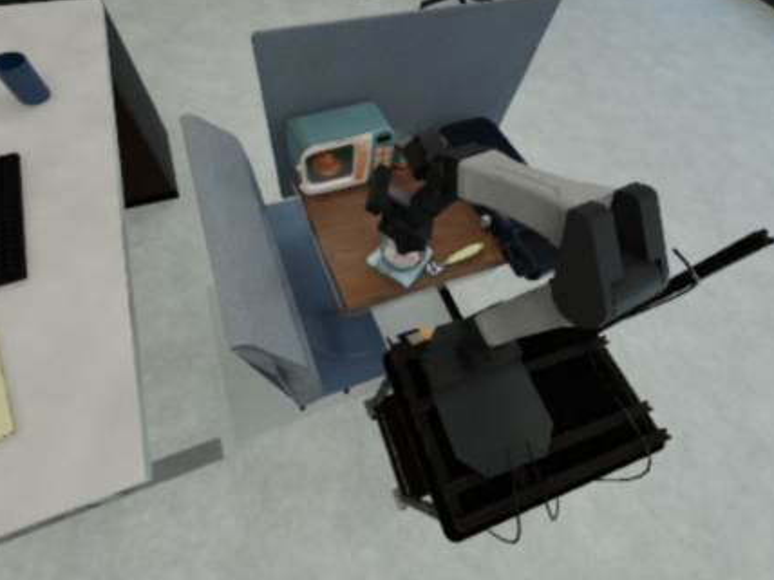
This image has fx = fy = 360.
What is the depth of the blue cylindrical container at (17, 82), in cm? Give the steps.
Physical size ≈ 8.4 cm
Opposite edges: (7, 89), (33, 67)
Size in pixels = √((33 - 7)² + (89 - 67)²) = 34 px
Distance from the camera = focal length × physical size / size in pixels = 360 × 8.4 / 34 = 88.9 cm
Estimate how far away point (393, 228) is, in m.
0.65
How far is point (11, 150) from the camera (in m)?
0.87
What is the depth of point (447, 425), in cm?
66.1
